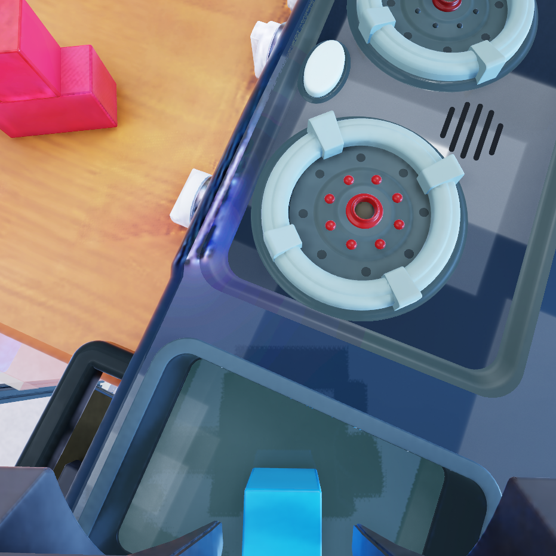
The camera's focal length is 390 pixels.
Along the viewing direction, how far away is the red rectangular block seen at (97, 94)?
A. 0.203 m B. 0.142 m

A. 0.203 m

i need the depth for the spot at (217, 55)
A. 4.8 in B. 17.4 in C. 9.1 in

C. 9.1 in

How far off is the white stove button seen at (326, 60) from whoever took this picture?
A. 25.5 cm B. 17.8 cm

B. 17.8 cm

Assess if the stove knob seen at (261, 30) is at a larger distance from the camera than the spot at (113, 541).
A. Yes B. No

A. Yes

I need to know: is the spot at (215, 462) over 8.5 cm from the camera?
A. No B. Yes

B. Yes

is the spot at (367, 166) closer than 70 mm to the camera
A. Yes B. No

B. No

